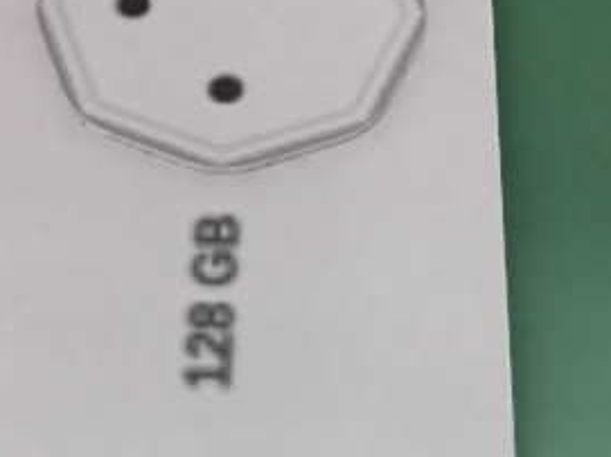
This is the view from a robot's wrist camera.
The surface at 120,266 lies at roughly 187 mm from the camera.
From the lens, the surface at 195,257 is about 188 mm away.
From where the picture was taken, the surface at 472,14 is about 211 mm away.
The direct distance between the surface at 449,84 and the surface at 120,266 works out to 54 mm.
